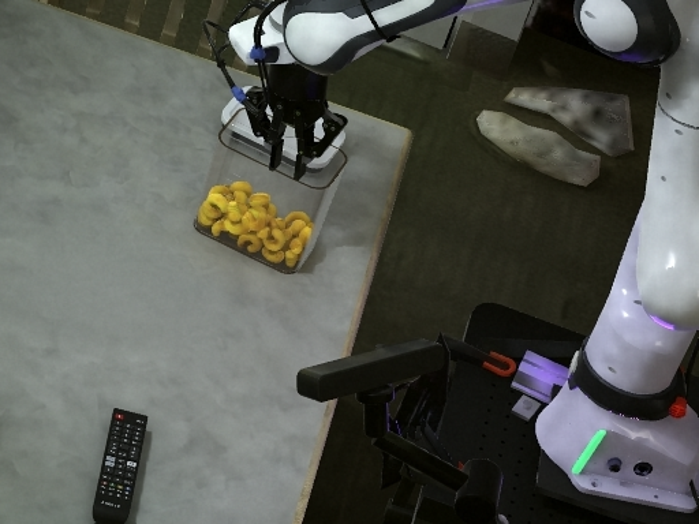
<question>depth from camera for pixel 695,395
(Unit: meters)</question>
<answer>It's about 3.33 m away.</answer>
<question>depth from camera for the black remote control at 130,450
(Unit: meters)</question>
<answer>It's about 2.87 m away.</answer>
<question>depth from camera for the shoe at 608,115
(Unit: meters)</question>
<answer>It's about 4.94 m away.</answer>
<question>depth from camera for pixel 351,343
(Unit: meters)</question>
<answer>It's about 3.16 m away.</answer>
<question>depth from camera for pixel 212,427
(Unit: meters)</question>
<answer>It's about 2.97 m away.</answer>
